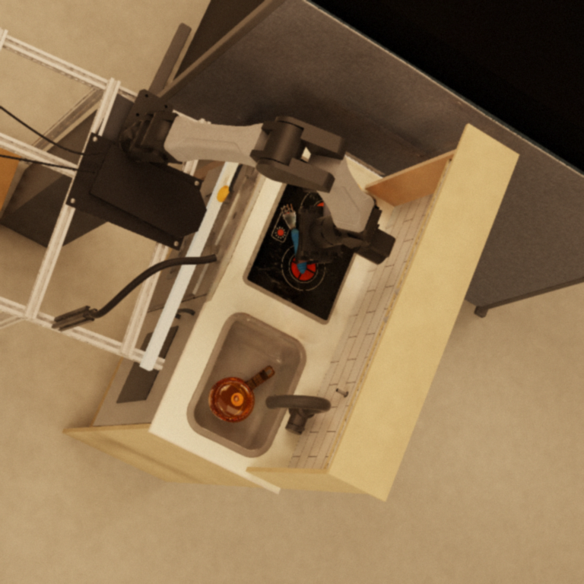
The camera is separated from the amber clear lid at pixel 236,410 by 2.6 m.
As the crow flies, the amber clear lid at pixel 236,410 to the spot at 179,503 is 0.7 m.
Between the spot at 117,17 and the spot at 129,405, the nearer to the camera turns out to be the spot at 129,405.
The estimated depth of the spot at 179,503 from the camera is 3.2 m.
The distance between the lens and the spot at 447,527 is 3.5 m.
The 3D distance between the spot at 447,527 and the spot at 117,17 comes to 1.5 m.
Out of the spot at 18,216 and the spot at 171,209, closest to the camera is the spot at 171,209.
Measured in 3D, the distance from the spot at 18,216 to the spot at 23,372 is 0.4 m.
